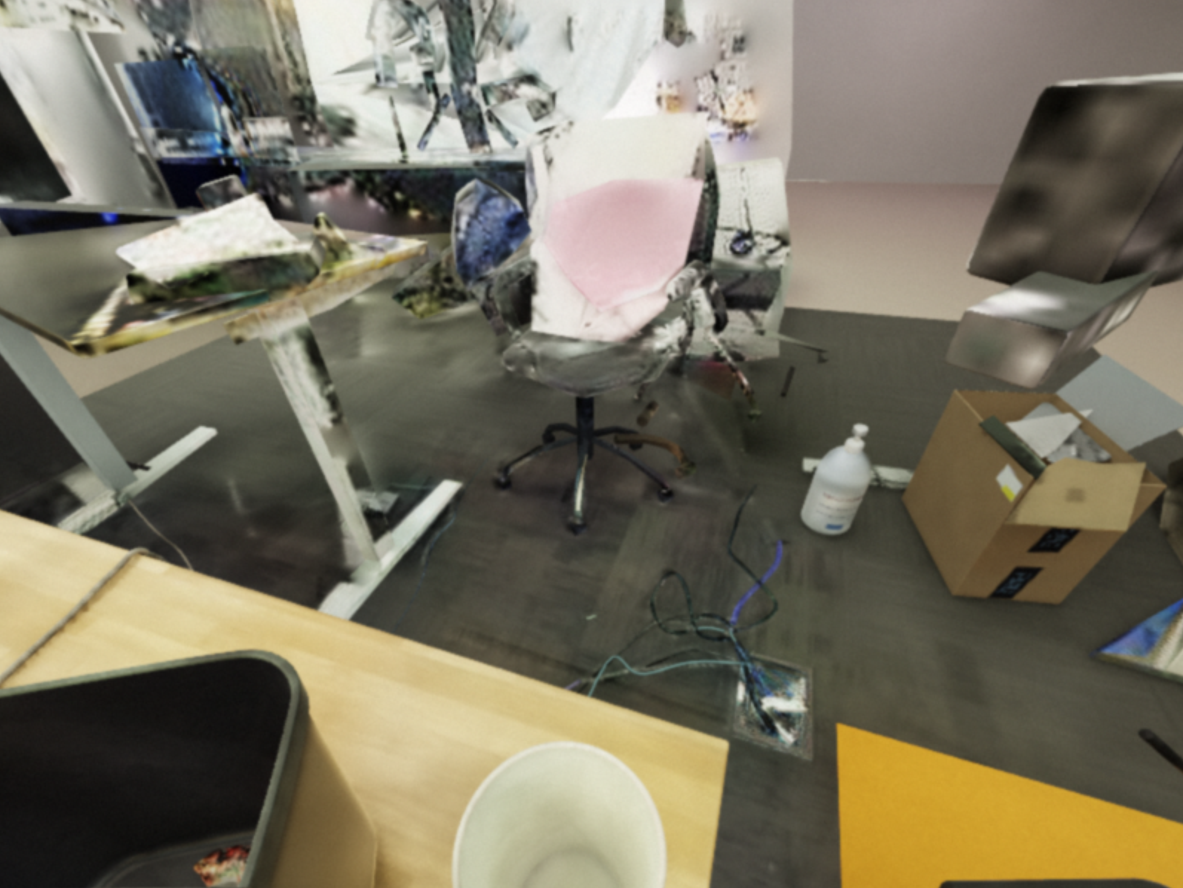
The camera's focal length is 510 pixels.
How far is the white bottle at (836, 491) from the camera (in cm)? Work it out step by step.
Actual size ≈ 34.9 cm
Opposite edges: (822, 533), (860, 424)
Size in the image = √((860 - 822)² + (533 - 424)²) = 115 px
Depth = focal length × actual size / size in the image = 510 × 34.9 / 115 = 154.8 cm
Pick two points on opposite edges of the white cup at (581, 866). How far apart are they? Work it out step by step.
Actual size ≈ 8.7 cm
Opposite edges: (451, 866), (666, 866)
Size in the image = 666 - 451 = 215 px
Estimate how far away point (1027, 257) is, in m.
0.080
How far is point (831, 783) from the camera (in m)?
1.012
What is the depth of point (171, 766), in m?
0.266
